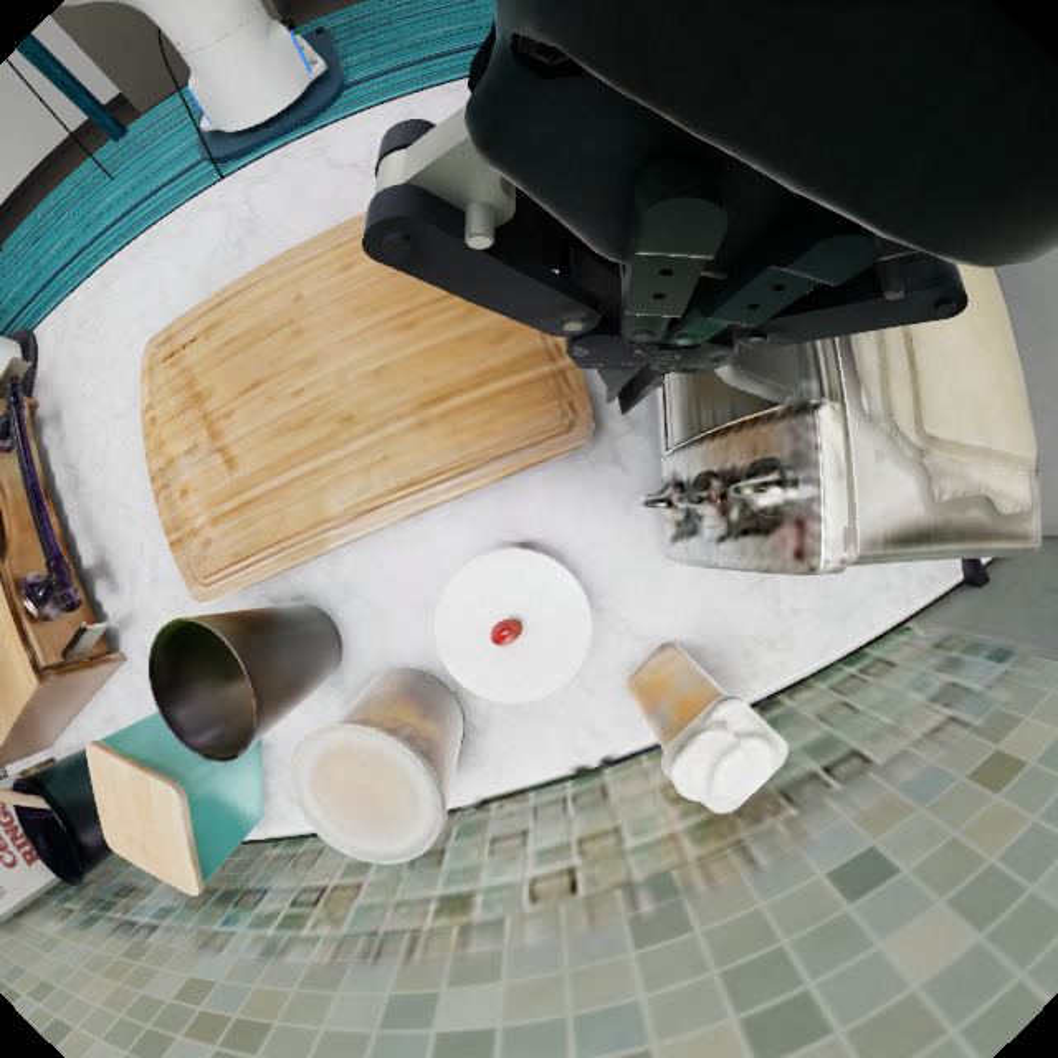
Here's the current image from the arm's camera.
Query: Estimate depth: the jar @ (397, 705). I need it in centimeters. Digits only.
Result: 31.1
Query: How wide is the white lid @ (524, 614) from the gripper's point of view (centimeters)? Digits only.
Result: 11.1
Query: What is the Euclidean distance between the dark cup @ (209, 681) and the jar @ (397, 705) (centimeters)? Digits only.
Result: 14.9
